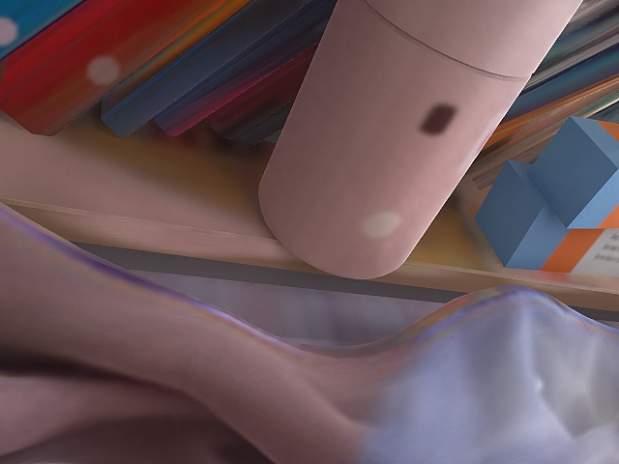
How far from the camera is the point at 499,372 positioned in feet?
0.755

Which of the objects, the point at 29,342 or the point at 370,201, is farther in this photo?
the point at 370,201

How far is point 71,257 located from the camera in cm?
17.3

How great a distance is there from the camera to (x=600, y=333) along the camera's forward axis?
0.292 metres

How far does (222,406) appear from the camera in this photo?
0.191m

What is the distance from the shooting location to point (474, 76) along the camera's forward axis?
0.698ft

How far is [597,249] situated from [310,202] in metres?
0.200

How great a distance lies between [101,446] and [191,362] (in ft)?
0.153

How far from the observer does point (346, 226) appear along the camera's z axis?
256mm

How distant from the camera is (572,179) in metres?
0.308

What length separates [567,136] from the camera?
0.315 meters

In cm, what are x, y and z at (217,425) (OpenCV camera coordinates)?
(-3.1, 6.4, 19.7)

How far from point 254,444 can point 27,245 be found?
0.312 ft

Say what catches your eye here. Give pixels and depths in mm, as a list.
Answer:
- pink vacuum flask (454,84): 214 mm

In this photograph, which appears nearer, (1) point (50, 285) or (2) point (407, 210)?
(1) point (50, 285)

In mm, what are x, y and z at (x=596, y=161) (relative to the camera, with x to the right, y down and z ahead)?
(142, -35, 296)

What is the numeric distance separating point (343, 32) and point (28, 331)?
0.152 metres

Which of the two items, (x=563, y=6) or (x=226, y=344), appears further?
(x=563, y=6)
